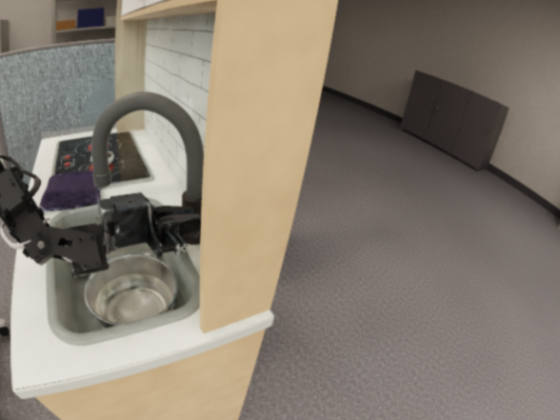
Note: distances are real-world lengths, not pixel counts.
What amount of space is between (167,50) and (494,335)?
164.6 centimetres

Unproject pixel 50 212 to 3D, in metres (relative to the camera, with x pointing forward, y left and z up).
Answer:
(0.372, 0.353, -0.005)

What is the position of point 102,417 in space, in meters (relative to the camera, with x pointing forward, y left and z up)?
(0.268, 0.214, -0.262)

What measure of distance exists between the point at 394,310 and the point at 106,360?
1203 mm

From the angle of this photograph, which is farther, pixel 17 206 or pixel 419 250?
pixel 419 250

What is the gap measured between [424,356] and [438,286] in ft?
1.548

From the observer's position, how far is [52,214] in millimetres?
370

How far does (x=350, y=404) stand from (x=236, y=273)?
84.0 cm

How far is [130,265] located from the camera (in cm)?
36.8

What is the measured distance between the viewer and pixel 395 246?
5.236 feet

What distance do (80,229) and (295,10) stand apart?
253 millimetres

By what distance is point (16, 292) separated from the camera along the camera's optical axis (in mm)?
244

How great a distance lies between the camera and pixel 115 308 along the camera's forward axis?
0.340 meters

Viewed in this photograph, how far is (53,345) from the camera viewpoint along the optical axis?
21.5 cm

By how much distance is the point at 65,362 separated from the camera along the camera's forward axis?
0.674 feet

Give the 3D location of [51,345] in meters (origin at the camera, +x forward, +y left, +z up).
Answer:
(0.214, 0.218, -0.134)

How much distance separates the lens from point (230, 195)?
202mm

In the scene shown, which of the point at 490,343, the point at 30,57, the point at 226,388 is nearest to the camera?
the point at 226,388

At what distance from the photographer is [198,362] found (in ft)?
0.992

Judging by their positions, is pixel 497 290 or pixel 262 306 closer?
pixel 262 306

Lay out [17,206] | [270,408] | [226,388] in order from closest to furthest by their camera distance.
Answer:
[17,206], [226,388], [270,408]

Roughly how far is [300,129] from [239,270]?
0.127 meters

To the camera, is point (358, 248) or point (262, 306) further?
point (358, 248)
